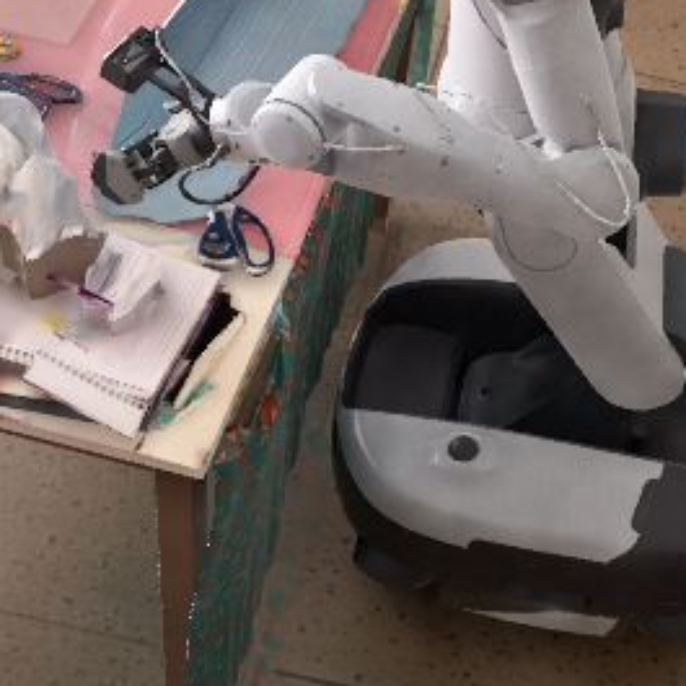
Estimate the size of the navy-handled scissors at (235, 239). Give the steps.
Physical size ≈ 8.4 cm
Endpoints: (204, 231), (274, 249)
Size in the image = √((274 - 204)² + (249 - 231)²) = 72 px
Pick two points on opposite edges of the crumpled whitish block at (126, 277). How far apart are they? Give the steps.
Physical size ≈ 10.1 cm
Endpoints: (88, 320), (149, 253)
Size in the image = √((149 - 88)² + (320 - 253)²) = 91 px
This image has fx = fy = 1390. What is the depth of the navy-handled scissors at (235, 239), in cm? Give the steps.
Distance = focal length × physical size / size in the image = 1390 × 8.4 / 72 = 162.2 cm
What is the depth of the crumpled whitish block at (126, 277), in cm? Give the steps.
Distance = focal length × physical size / size in the image = 1390 × 10.1 / 91 = 154.3 cm
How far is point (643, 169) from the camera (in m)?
1.78
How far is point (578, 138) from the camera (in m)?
1.43
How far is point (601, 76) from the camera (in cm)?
141.6
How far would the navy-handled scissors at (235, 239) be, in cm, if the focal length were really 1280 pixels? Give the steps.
Distance = focal length × physical size / size in the image = 1280 × 8.4 / 72 = 149.3 cm
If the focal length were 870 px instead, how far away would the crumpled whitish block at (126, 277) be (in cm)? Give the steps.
Distance = focal length × physical size / size in the image = 870 × 10.1 / 91 = 96.6 cm
